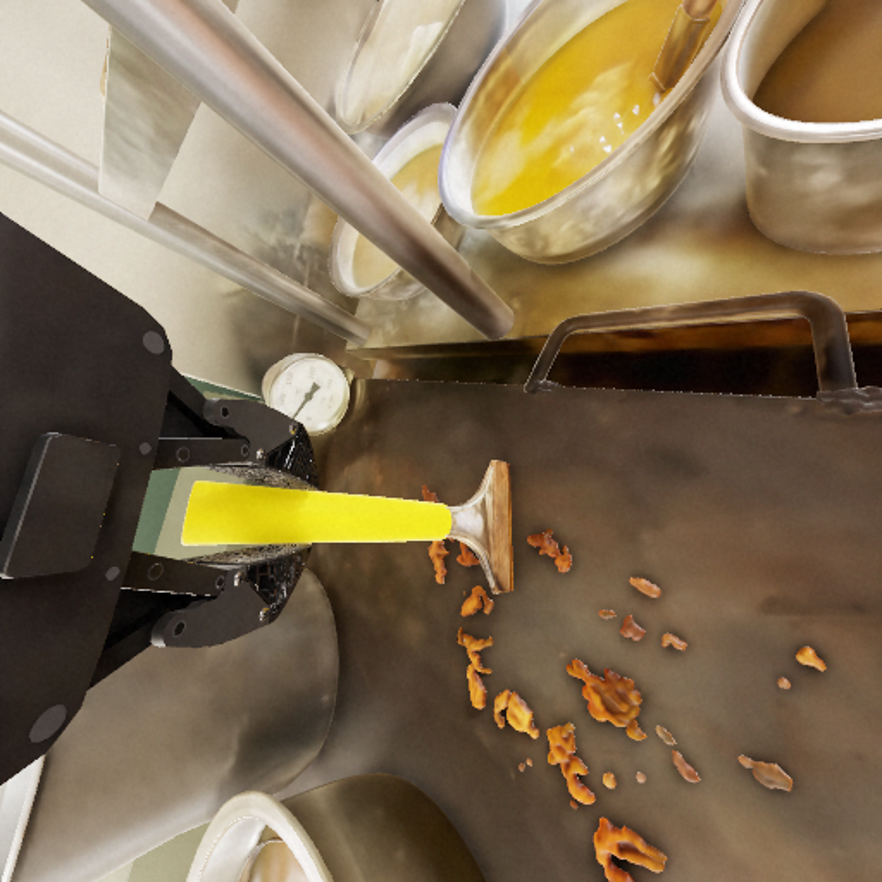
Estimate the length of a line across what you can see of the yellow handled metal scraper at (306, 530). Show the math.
True size ≈ 20.0 cm
Edge pixels: (182, 534), (511, 526)
Size in the image = sqrt((511 - 182)^2 + (534 - 526)^2) = 329 px
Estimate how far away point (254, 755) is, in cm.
29.2
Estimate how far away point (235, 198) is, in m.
0.506
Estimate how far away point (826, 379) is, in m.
0.174
